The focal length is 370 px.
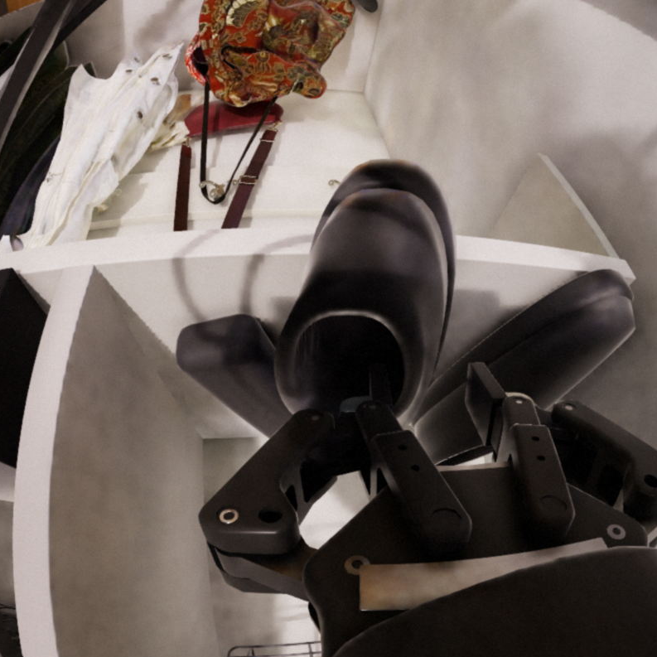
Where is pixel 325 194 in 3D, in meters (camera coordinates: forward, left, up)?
(0.640, 0.008, 0.240)

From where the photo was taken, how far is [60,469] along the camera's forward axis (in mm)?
113

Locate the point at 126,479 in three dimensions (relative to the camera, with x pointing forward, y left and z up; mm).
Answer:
(178, 115, -82)

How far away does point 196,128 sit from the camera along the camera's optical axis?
0.71 metres

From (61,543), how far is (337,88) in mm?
1180

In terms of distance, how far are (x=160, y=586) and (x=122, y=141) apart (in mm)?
651

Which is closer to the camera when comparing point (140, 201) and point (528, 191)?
point (528, 191)

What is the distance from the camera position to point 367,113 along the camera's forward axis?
0.89 meters

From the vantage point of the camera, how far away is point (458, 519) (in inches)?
2.61

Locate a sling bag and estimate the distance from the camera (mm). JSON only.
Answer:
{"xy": [236, 208], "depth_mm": 554}

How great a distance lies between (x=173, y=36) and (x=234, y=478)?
1.14 m

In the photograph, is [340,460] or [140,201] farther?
[140,201]

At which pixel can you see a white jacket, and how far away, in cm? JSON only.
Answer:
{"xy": [121, 137], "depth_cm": 51.3}

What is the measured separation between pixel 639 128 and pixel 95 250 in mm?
363

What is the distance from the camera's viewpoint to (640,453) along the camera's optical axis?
79 mm

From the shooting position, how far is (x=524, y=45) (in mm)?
288

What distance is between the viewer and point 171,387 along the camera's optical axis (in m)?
0.28

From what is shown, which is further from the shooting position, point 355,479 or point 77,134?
point 77,134

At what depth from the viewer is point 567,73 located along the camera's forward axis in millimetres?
240
